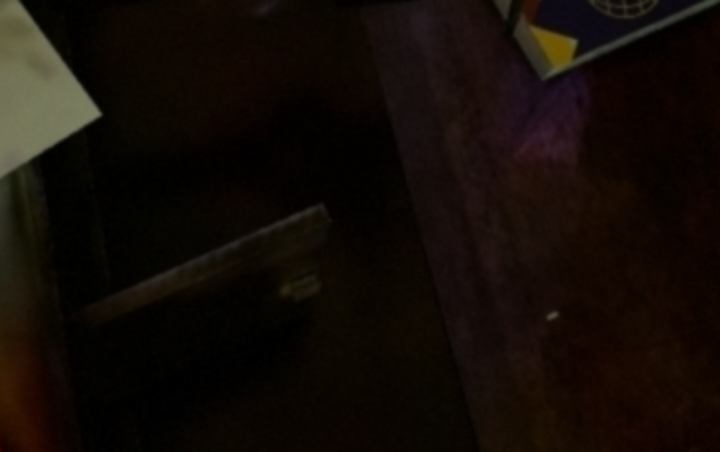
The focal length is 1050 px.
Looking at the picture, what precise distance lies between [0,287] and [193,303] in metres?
0.109

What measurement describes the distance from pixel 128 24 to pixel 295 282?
0.293m

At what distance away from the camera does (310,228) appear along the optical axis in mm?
517

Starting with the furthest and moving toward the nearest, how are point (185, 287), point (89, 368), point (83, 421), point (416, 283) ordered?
point (416, 283), point (83, 421), point (89, 368), point (185, 287)

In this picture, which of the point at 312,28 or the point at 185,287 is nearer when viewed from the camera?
the point at 185,287

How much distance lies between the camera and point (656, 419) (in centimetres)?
74.7

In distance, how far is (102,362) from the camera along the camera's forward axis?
57.3 centimetres

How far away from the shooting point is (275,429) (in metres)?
0.712

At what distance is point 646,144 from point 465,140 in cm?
13.7

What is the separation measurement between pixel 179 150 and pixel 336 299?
159mm

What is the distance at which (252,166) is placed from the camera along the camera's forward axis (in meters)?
0.764

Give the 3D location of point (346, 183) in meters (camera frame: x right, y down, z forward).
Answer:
(-0.010, -0.031, 0.767)

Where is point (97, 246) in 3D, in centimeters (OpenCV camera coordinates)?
(-18.7, 1.5, 73.3)

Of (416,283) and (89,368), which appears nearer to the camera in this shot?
(89,368)

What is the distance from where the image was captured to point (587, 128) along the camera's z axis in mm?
806

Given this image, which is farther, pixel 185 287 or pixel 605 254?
pixel 605 254

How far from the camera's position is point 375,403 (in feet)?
2.375

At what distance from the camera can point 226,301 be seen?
577mm

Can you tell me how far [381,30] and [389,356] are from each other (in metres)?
0.250

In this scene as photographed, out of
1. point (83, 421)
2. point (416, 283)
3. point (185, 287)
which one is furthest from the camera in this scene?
point (416, 283)

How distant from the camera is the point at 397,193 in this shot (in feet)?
2.523

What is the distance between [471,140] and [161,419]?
304mm

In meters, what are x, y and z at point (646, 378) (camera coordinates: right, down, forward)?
(0.199, 0.106, 0.755)
